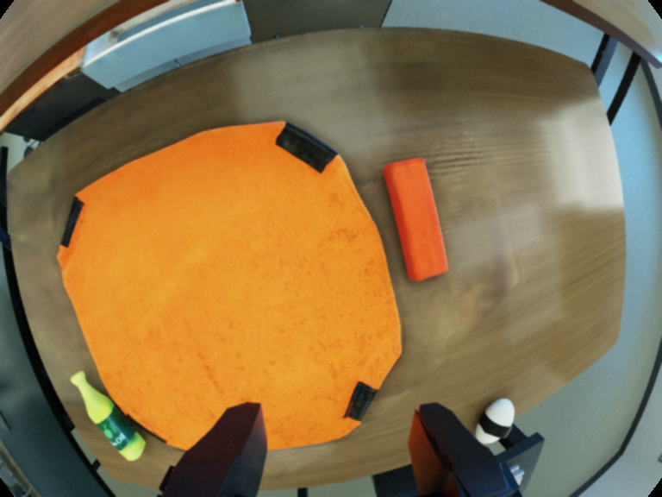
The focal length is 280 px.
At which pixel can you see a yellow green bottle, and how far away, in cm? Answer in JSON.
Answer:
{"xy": [109, 418], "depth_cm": 17.4}

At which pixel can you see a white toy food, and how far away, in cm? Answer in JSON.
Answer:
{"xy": [489, 425], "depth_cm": 20.4}

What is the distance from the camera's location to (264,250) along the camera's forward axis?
0.640ft

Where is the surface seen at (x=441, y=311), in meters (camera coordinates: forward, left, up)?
(0.214, -0.092, -0.052)

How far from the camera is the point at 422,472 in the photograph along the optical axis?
0.209ft

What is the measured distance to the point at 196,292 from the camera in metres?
0.193

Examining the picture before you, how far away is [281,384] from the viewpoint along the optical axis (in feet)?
0.676

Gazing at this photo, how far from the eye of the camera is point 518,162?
0.209 metres

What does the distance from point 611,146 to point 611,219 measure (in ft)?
0.343

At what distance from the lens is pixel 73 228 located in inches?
6.81

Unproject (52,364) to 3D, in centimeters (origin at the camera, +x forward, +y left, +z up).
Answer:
(18.5, 32.7, -13.6)

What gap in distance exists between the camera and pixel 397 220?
0.647ft

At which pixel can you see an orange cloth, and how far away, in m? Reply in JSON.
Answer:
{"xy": [271, 309], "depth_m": 0.200}

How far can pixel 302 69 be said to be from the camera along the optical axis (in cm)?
18.6

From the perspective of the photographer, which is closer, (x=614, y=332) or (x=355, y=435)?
(x=355, y=435)

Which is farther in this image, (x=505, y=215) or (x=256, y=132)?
(x=505, y=215)

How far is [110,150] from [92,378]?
0.230 m

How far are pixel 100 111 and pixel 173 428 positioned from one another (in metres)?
0.310

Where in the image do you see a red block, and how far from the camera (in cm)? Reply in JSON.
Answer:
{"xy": [410, 180], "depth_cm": 18.6}

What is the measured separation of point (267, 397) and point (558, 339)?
319mm

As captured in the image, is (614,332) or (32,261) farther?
(614,332)
